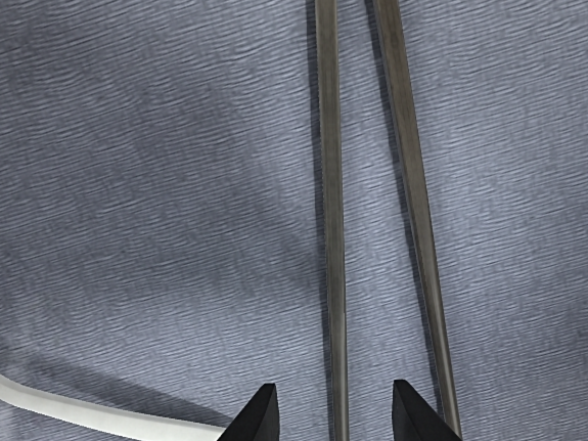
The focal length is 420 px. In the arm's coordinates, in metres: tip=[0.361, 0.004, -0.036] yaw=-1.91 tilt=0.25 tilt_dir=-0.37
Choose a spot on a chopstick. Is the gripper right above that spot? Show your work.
Chopstick: pixel (420, 218)
Where the gripper would land: (332, 346)
Error right in the picture ≈ 0.029 m
Error up in the picture ≈ 0.042 m
Picture right, in the arm's axes = (cos(yaw), sin(yaw)) = (cos(-1.91), sin(-1.91)) = (-0.333, -0.943)
Picture up, in the arm's axes = (-sin(yaw), cos(yaw)) = (0.943, -0.333)
Move = error right * picture right + error up * picture up = 0.029 * (-0.333, -0.943) + 0.042 * (0.943, -0.333) = (0.030, -0.041) m
Goal = tip + move = (0.361, 0.004) + (0.030, -0.041) = (0.391, -0.037) m
Distance to move = sqrt(0.030^2 + (-0.041)^2) = 0.051 m
Lined up (within 0.02 m)? 0.051 >= 0.02, so no
